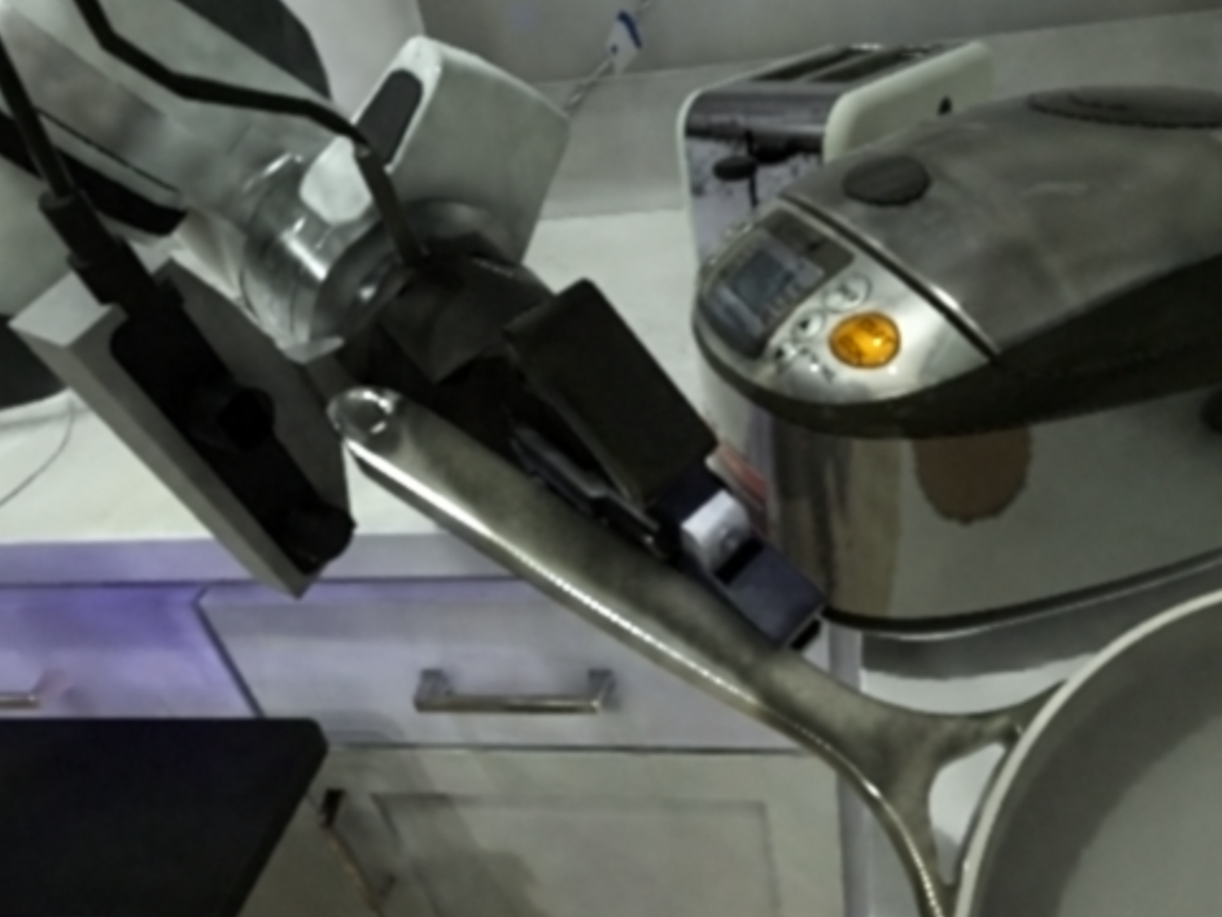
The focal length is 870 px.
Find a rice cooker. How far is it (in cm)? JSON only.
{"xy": [927, 317], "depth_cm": 31.6}
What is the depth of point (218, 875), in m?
0.529
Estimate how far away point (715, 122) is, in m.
0.635
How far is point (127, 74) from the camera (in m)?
0.253
